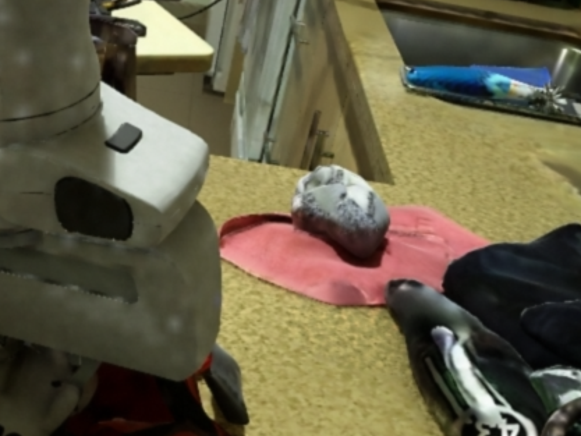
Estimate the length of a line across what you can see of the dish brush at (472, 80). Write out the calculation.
Physical size ≈ 21.2 cm
Edges: (412, 68), (565, 100)
Apparent size = √((565 − 412)² + (100 − 68)²) = 156 px
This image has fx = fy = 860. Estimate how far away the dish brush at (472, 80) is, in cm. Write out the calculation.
Depth = focal length × physical size / apparent size = 860 × 21.2 / 156 = 116.9 cm
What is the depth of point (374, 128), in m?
1.059
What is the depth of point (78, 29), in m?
0.320
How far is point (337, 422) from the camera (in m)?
0.599
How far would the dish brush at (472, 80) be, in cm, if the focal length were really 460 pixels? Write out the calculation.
Depth = focal length × physical size / apparent size = 460 × 21.2 / 156 = 62.5 cm
